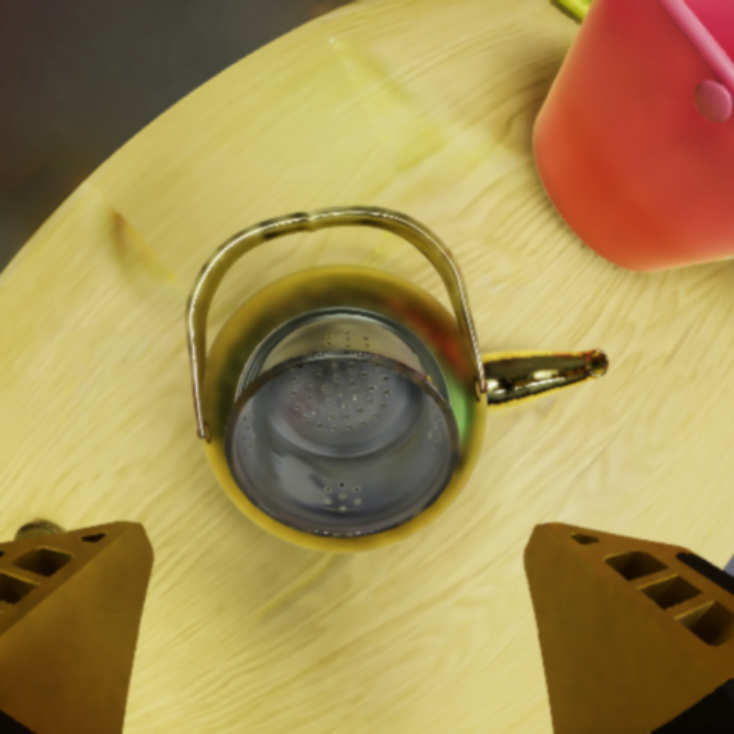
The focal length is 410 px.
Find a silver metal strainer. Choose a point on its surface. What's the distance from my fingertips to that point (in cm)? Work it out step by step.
Where the fingertips would meet: at (335, 550), depth ≈ 8.7 cm
Silver metal strainer: at (386, 445), depth ≈ 17.1 cm
Ahead = object depth - fingertip depth = 17.1 - 8.7 = 8.4 cm
Right of the fingertips ≈ 2.1 cm
Down from the fingertips ≈ -0.9 cm
Distance = √(ahead² + right² + down²) = √(8.4² + 2.1² + (-0.9)²) = 8.7 cm
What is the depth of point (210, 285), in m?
0.158
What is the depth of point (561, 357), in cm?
16.4
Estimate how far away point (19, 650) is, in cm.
3.9
